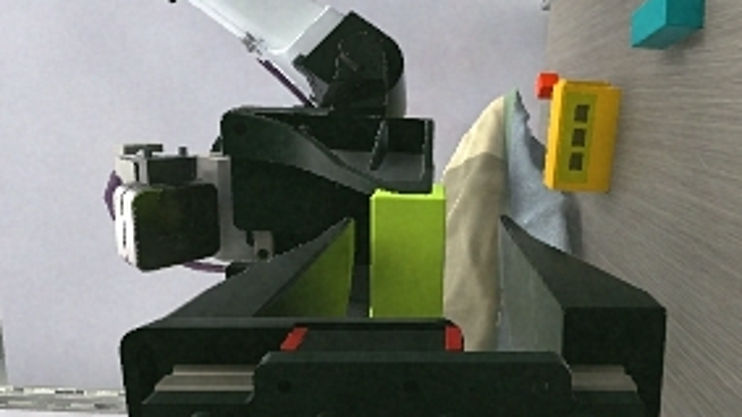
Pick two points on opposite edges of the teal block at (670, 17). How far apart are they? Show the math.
True size ≈ 5.1 cm
Edges: (631, 17), (704, 17)
Size in pixels = 704 - 631 = 73 px
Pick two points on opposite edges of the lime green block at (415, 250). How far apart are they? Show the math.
True size ≈ 2.4 cm
Edges: (372, 249), (445, 251)
Size in pixels = √((445 - 372)² + (251 - 249)²) = 73 px
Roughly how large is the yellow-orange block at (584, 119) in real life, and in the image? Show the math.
True size ≈ 9.9 cm
Edges: (577, 190), (588, 81)
Size in pixels = √((588 - 577)² + (190 - 81)²) = 110 px
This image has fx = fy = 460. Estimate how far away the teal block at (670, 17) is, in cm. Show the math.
Distance from the camera = focal length · true size / size in pixels = 460 · 5.1 / 73 = 32.1 cm
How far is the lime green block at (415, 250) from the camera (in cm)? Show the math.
Distance from the camera = focal length · true size / size in pixels = 460 · 2.4 / 73 = 15.1 cm
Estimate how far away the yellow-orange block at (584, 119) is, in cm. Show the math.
Distance from the camera = focal length · true size / size in pixels = 460 · 9.9 / 110 = 41.4 cm
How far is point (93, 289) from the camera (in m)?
0.82
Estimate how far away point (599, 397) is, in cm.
7.5
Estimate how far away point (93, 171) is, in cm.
78.2
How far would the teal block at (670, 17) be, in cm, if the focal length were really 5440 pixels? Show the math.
Distance from the camera = focal length · true size / size in pixels = 5440 · 5.1 / 73 = 380.1 cm
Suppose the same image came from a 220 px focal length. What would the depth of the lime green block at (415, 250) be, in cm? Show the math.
Distance from the camera = focal length · true size / size in pixels = 220 · 2.4 / 73 = 7.2 cm
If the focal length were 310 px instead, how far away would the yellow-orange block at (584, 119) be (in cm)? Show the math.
Distance from the camera = focal length · true size / size in pixels = 310 · 9.9 / 110 = 27.9 cm
